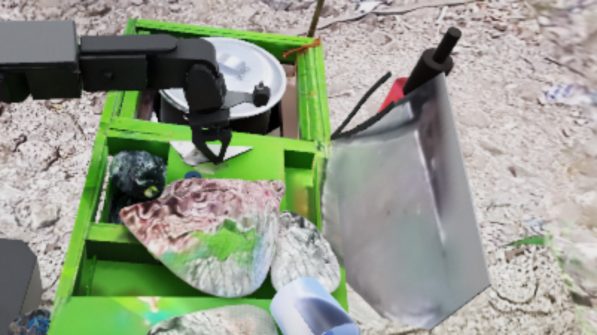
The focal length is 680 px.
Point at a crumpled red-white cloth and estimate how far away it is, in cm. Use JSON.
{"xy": [194, 224], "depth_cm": 106.1}
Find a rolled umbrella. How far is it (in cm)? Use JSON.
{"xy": [423, 69], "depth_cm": 113.4}
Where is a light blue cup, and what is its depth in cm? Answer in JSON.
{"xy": [311, 322], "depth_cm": 92.1}
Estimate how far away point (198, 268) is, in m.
1.042
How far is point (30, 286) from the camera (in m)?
2.131
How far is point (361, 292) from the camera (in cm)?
110.4
